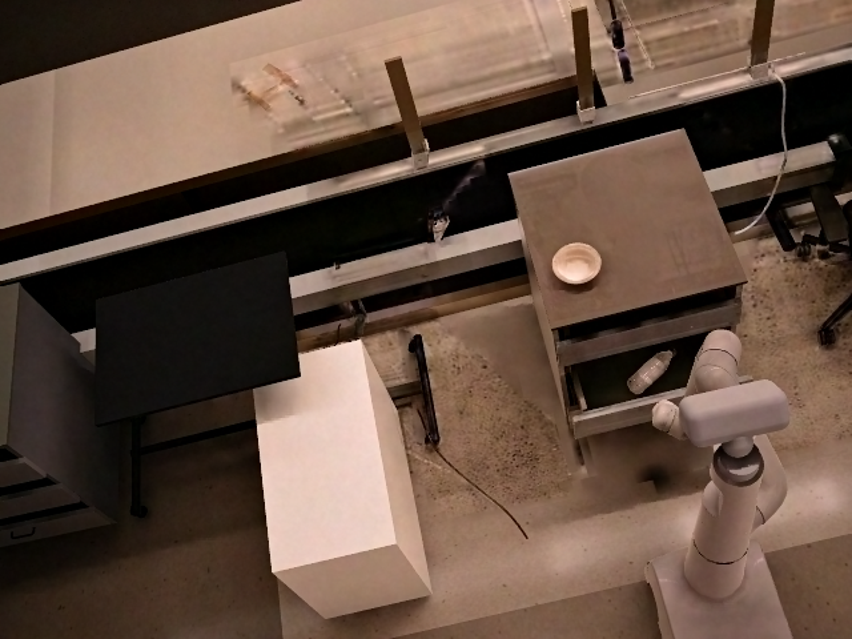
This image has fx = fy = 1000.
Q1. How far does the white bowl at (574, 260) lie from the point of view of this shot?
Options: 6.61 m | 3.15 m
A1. 3.15 m

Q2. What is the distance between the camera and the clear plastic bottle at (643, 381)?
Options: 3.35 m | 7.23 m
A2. 3.35 m

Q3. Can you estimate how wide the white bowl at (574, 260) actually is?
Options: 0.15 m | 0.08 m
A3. 0.15 m

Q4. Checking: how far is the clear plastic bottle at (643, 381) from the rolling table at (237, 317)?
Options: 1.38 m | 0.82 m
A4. 1.38 m

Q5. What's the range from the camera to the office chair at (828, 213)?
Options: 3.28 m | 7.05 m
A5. 3.28 m

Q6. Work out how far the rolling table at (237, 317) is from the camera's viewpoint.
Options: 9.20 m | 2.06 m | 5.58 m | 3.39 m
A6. 3.39 m

